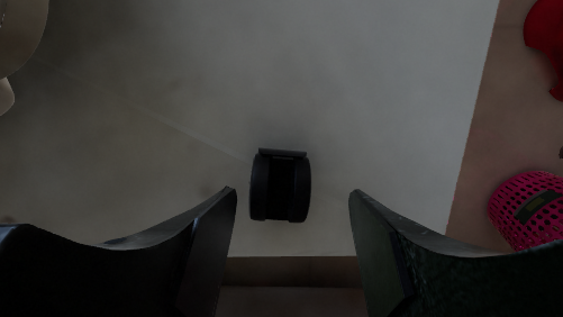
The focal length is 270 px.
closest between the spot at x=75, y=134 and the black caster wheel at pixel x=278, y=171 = black caster wheel at pixel x=278, y=171
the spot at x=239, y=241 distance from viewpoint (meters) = 0.232
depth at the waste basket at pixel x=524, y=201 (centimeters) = 58.7
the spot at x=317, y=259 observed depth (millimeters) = 787
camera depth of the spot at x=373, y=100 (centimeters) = 18.2
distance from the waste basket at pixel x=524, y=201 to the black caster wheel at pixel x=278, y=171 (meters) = 0.697
